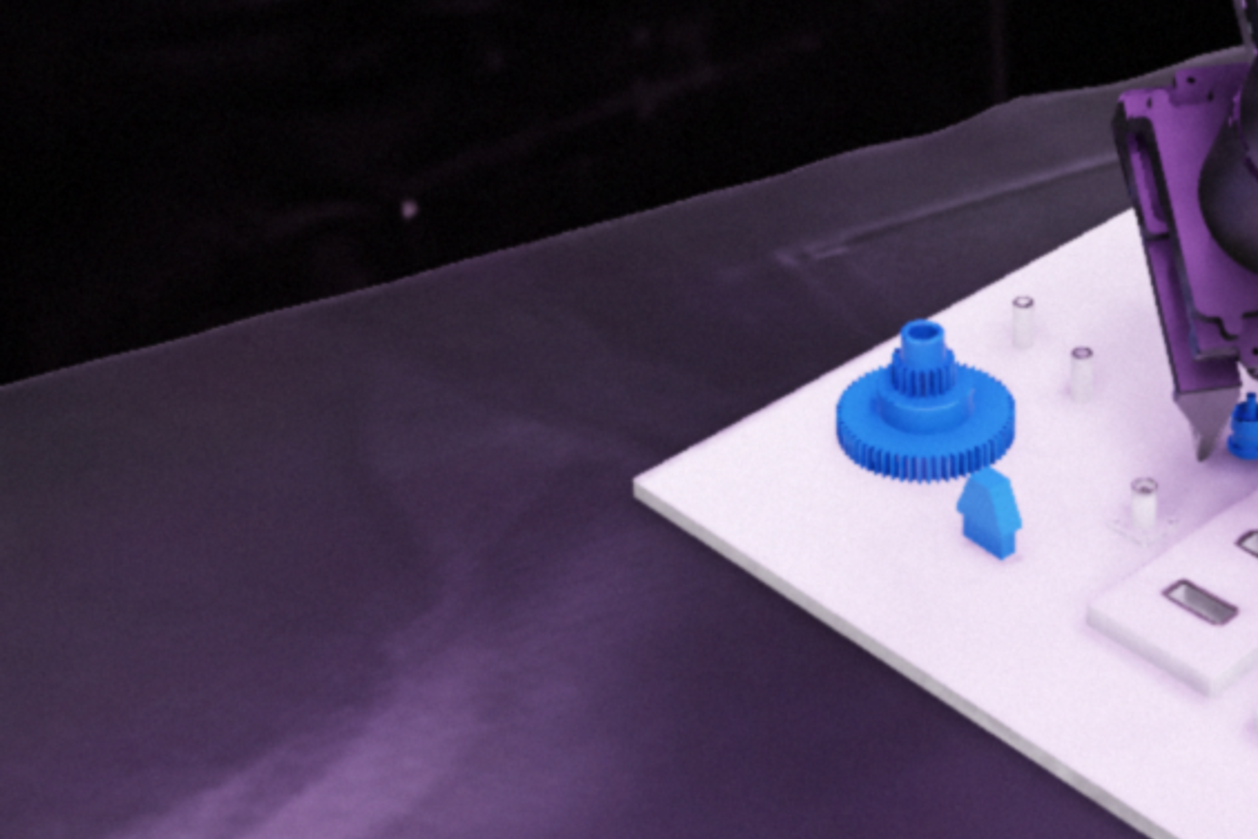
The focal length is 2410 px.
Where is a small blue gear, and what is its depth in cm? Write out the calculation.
Location: (926, 375)
Edges: (922, 319), (922, 396)
Span in pixels = 396 - 319 = 77 px
Actual span ≈ 2.6 cm
Distance = focal length * actual span / span in pixels = 2410 * 2.6 / 77 = 81.4 cm
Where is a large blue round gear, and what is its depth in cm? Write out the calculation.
Location: (864, 427)
Edges: (836, 422), (1014, 422)
Span in pixels = 1014 - 836 = 178 px
Actual span ≈ 6.1 cm
Distance = focal length * actual span / span in pixels = 2410 * 6.1 / 178 = 82.6 cm
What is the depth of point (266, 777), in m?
0.710
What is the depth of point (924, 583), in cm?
76.7
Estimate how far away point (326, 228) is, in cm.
136.3
